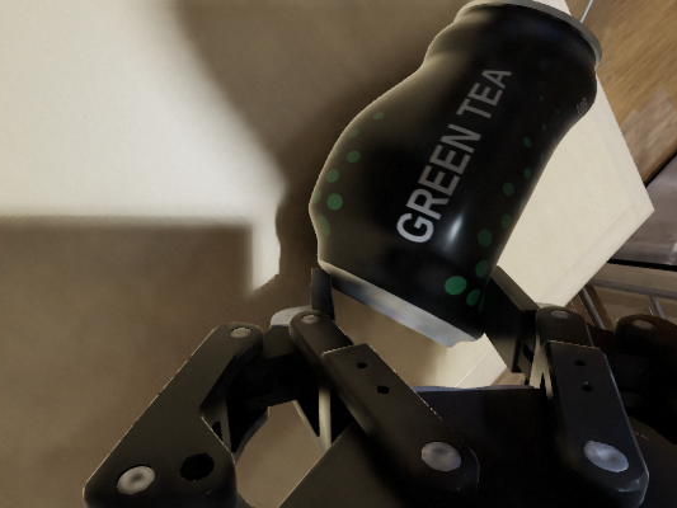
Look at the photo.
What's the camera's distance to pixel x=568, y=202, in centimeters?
It's about 24.6 cm away.
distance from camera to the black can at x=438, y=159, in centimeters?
The black can at x=438, y=159 sits about 13.0 cm away.
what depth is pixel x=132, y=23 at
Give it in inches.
About 6.0 in from the camera.
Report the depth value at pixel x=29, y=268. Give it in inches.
About 5.8 in from the camera.
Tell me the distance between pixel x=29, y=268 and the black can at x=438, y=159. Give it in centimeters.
Roughly 13.7 cm in a straight line.
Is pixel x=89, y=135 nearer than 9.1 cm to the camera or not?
No.
